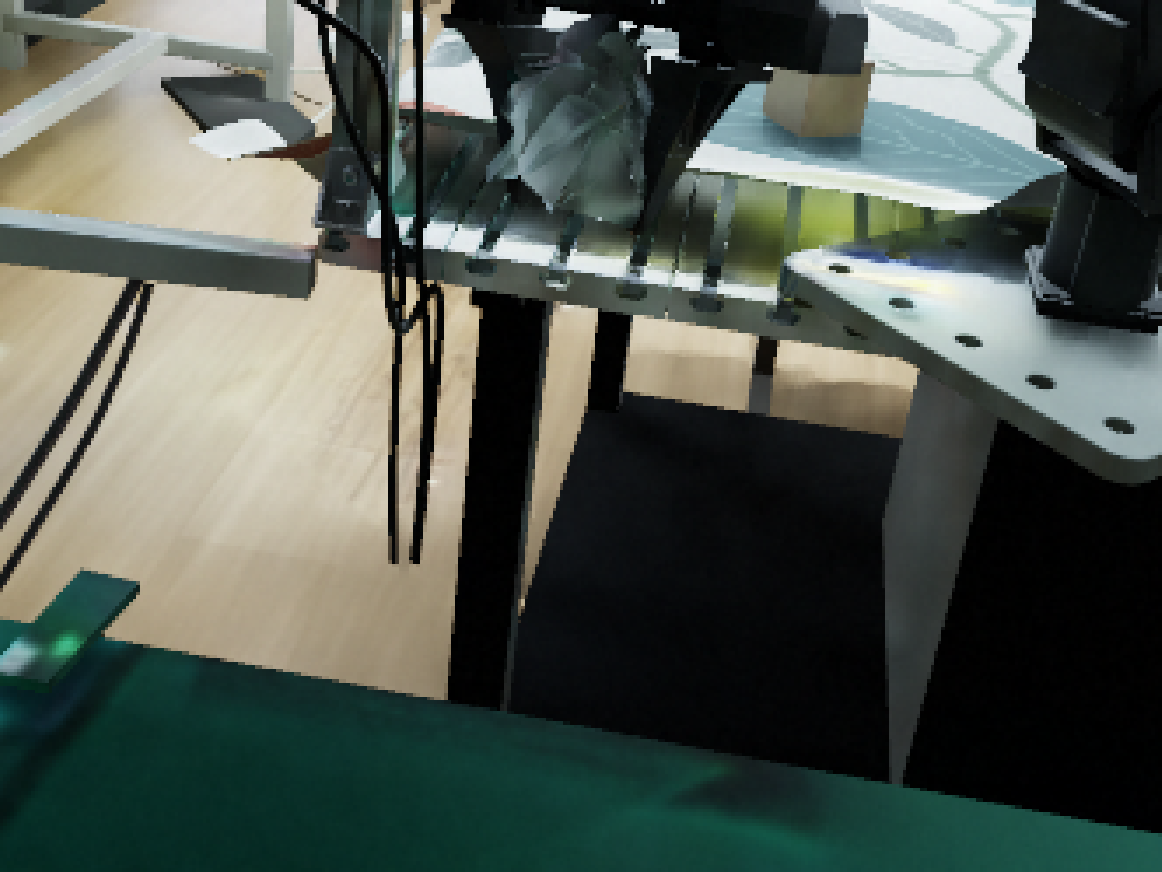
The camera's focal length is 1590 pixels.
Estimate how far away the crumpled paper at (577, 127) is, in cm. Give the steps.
Actual size: about 7.6 cm
Edge pixels: (560, 209), (603, 14)
Size in the image = sqrt((603 - 560)^2 + (209 - 14)^2) = 200 px
Distance from the camera = focal length * actual size / size in the image = 1590 * 7.6 / 200 = 60.4 cm
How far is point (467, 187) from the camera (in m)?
0.92
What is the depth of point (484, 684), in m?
1.12
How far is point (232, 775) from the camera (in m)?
0.51
